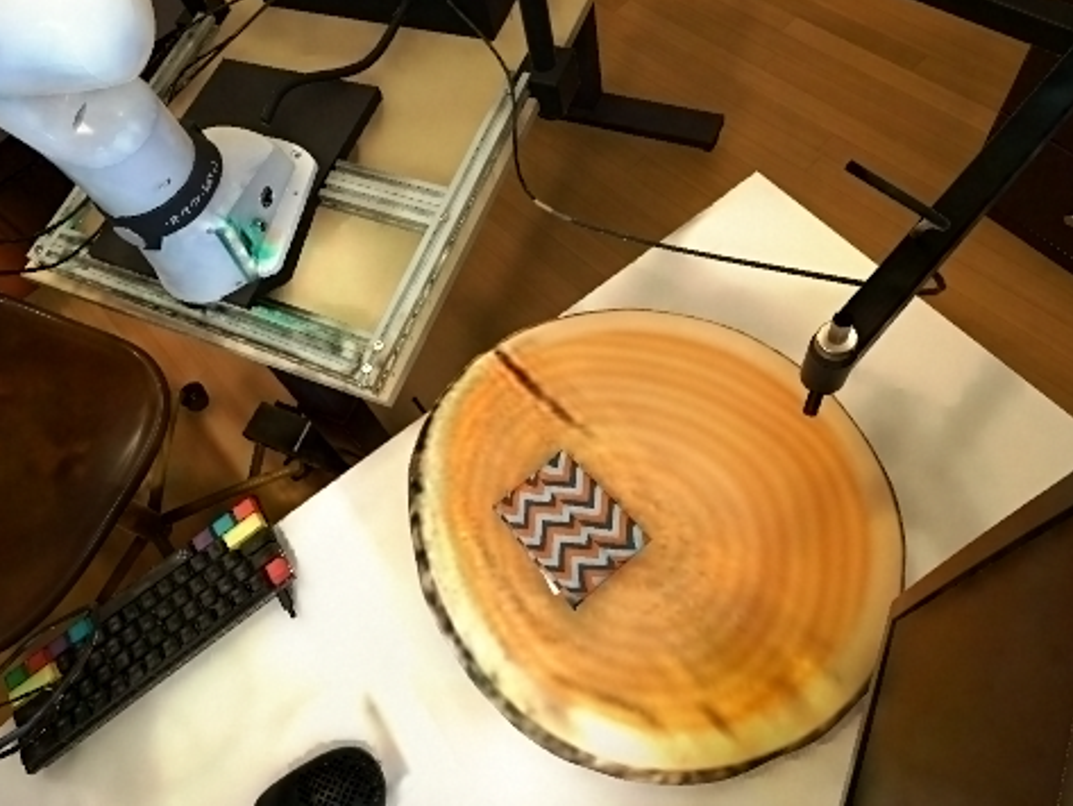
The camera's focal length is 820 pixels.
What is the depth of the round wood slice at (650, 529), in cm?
64.1
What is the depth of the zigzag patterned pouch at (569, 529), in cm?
63.6
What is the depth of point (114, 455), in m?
1.22
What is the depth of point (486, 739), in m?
0.68
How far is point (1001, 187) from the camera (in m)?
0.41
